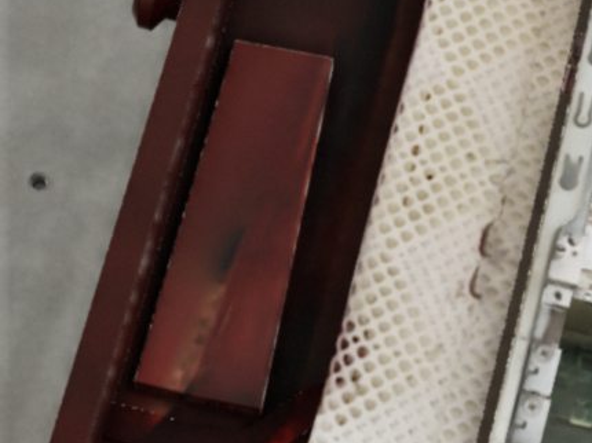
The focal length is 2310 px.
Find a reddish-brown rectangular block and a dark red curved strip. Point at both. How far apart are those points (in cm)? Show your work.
Reddish-brown rectangular block: at (244, 167), depth ≈ 104.9 cm
Dark red curved strip: at (302, 405), depth ≈ 102.5 cm
Gap across the image ≈ 11.0 cm
Depth gap = 104.9 − 102.5 = 2.4 cm
Straight-line distance = √(gap across the image² + depth gap²) = √(11.0² + 2.4²) = 11.3 cm
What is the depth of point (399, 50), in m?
1.082
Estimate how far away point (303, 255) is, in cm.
105.0
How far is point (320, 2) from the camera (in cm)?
108.8
